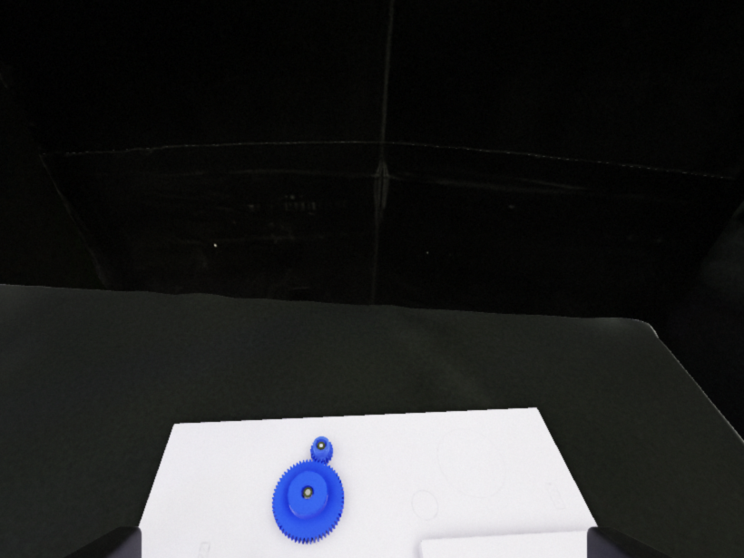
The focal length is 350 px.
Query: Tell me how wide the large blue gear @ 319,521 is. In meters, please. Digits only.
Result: 0.061
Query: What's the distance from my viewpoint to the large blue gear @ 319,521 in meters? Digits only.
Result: 0.287
